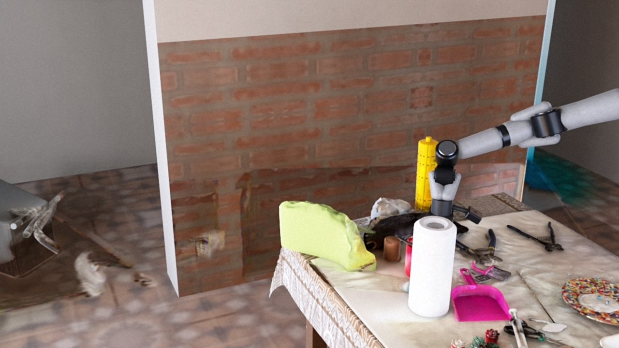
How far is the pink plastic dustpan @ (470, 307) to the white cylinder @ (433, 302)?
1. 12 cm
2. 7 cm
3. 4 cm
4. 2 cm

1.

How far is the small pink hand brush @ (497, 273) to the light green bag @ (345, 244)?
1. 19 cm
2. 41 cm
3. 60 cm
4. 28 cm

2.

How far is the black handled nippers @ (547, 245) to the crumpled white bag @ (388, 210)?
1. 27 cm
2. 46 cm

2.

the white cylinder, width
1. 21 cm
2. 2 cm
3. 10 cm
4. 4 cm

3.

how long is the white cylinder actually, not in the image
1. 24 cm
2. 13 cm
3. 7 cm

1.

